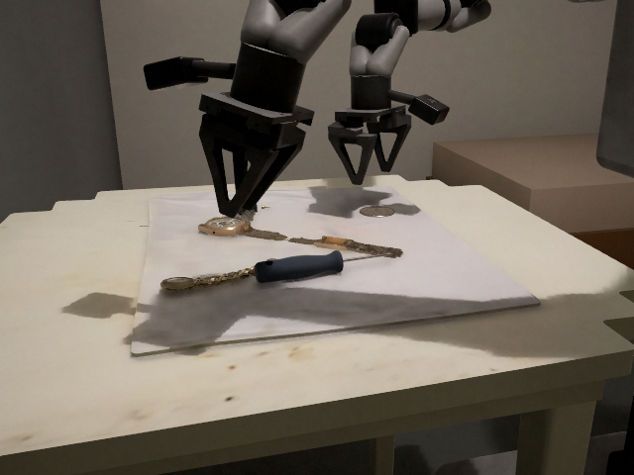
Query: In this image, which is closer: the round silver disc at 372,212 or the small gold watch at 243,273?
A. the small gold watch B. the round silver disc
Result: A
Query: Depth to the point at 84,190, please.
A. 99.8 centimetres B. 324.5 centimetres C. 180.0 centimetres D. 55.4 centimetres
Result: C
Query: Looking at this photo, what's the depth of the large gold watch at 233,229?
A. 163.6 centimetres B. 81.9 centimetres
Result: B
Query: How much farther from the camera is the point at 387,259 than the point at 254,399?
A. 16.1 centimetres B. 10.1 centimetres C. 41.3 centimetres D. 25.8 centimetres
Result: D
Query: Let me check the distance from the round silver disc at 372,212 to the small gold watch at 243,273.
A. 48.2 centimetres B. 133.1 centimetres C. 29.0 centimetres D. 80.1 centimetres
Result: C
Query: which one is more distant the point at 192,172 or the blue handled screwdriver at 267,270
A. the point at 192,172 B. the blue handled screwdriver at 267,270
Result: A
